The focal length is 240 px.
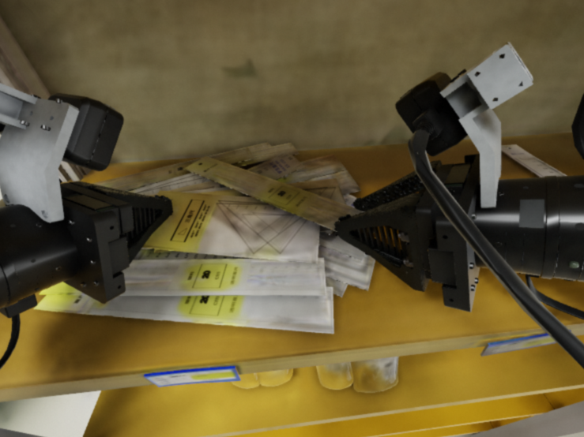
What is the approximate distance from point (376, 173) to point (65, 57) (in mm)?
434

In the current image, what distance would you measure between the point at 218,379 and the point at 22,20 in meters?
0.447

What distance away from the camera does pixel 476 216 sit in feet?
0.458

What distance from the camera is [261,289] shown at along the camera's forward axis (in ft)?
0.663

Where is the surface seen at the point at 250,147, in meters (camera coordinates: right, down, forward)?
(-0.067, -0.114, 0.392)

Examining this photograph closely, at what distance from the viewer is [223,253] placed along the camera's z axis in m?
0.228

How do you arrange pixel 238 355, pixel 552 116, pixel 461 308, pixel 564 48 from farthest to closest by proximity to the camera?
pixel 552 116 > pixel 564 48 > pixel 238 355 > pixel 461 308

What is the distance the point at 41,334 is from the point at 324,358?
0.724ft

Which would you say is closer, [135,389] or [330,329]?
[330,329]

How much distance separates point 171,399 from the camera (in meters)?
0.388

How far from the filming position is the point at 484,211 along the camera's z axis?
0.138 metres

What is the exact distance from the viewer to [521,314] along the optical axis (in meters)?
0.193

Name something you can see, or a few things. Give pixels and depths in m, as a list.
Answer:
- long ruler packet (210,169): 0.310 m

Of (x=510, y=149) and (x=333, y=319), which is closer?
(x=333, y=319)

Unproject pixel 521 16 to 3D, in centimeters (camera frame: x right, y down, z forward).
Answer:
(30.9, -27.1, 32.5)

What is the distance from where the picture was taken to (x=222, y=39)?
0.311 metres

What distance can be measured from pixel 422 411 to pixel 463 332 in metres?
0.581

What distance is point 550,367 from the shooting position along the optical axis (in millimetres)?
409
